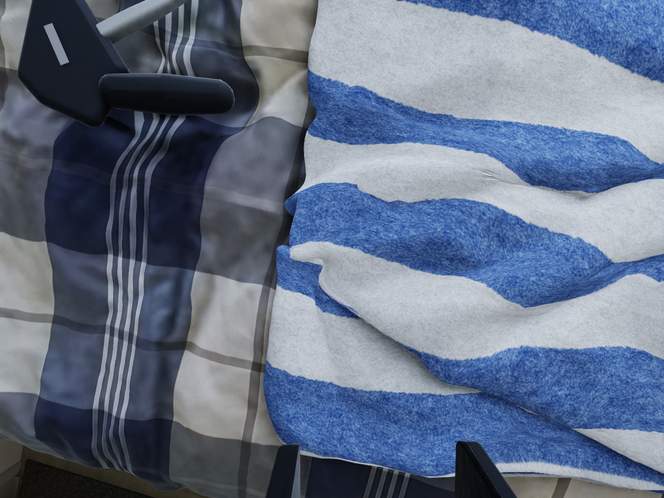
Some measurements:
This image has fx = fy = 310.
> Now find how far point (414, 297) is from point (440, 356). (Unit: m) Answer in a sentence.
The estimated distance from point (414, 297) to point (440, 356) is 0.050 m.
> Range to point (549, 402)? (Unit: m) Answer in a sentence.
Along the camera's viewing axis, point (549, 402) is 0.249 m out.
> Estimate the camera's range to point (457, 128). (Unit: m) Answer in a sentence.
The distance from the camera to point (457, 128) is 0.239 m.
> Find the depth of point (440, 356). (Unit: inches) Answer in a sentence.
Point (440, 356) is at a depth of 9.5 in.
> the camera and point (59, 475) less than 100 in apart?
Yes.
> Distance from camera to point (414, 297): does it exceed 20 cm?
Yes.
